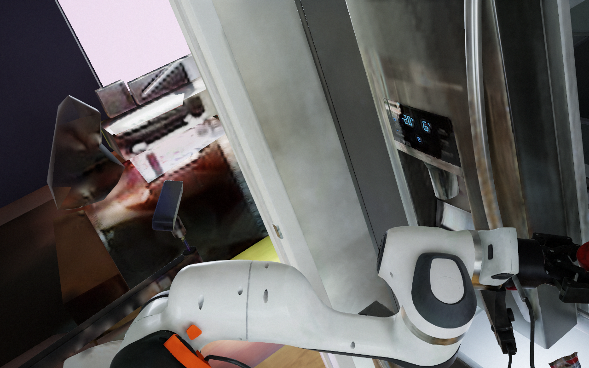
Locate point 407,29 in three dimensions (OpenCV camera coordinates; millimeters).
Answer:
(218, -299, 1046)

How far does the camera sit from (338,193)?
6.138ft

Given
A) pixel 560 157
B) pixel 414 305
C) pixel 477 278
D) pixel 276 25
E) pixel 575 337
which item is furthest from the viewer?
pixel 276 25

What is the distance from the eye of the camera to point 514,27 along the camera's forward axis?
86.6 cm

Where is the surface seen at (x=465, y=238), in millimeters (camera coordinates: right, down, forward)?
(248, 79, 780)

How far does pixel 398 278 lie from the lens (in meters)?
0.753

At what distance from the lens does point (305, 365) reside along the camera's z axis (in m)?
2.544

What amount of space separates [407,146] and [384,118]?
94 millimetres

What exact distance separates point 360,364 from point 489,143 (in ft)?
4.561

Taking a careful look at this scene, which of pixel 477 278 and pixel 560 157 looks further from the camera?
pixel 560 157

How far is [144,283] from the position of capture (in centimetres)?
119.2

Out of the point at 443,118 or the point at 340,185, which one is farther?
the point at 340,185

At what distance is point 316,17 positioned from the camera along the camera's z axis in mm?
1551

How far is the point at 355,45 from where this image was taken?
145.6 cm

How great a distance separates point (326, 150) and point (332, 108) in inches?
5.61

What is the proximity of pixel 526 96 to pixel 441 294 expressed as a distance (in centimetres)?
42.0

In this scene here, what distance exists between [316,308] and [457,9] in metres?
0.543

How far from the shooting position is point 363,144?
66.62 inches

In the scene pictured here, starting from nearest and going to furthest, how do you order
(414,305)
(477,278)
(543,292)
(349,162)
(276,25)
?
(414,305) < (477,278) < (543,292) < (276,25) < (349,162)

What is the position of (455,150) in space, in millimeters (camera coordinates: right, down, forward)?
(328, -68, 1102)

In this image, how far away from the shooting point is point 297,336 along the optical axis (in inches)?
28.49

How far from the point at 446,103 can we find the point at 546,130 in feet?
0.617

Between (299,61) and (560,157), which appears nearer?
(560,157)
